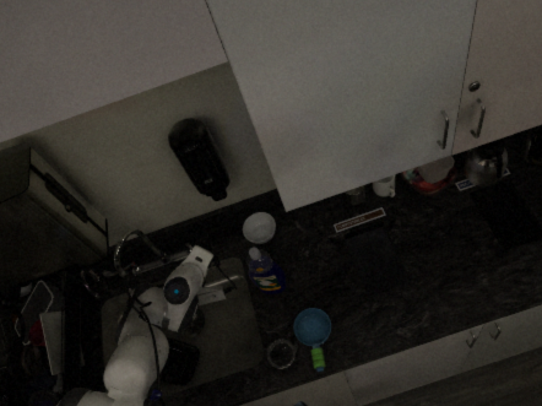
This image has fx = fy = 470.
The depth of the spot at pixel (93, 162) is 1.33 m.
The distance separating the blue dish soap bottle seen at (266, 266) and the spot at pixel (374, 253) is roughly 0.82 m.
The spot at pixel (93, 162) lies at a distance from the spot at pixel (64, 12) of about 0.74 m.
Looking through the camera, the blue dish soap bottle seen at (266, 266) is about 1.38 m away.
From the camera's viewpoint, the closer of the spot at pixel (64, 12) and the spot at pixel (374, 253) is the spot at pixel (64, 12).
